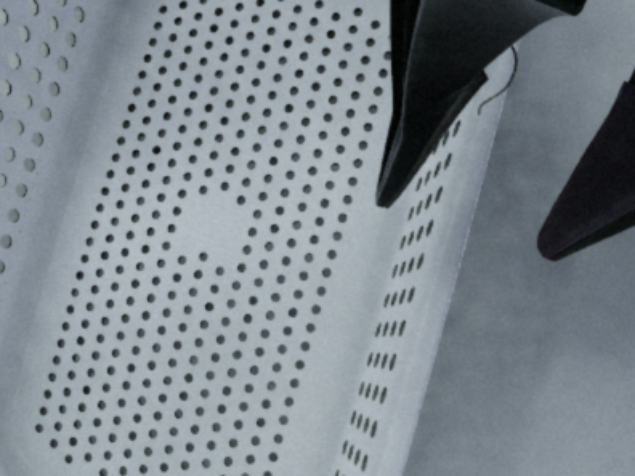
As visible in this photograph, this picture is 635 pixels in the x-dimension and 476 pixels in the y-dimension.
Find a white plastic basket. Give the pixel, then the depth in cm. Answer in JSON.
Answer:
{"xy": [113, 64], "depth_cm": 39.1}

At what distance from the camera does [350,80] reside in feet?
1.187

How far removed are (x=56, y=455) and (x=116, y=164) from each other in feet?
0.529

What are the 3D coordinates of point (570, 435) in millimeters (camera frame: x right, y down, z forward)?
(116, 91, 310)

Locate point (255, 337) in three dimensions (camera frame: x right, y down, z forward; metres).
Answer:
(-0.032, 0.051, 0.343)

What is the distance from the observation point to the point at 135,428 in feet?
1.134

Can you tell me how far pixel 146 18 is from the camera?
393 mm

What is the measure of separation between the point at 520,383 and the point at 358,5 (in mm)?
209

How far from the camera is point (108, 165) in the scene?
0.379m

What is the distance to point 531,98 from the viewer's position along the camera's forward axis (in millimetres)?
346

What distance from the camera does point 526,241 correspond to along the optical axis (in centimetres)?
33.2

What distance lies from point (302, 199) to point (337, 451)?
5.02 inches

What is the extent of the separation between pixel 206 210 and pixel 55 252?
0.090 m

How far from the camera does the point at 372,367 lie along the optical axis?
0.976ft

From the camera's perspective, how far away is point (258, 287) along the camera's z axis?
1.143ft
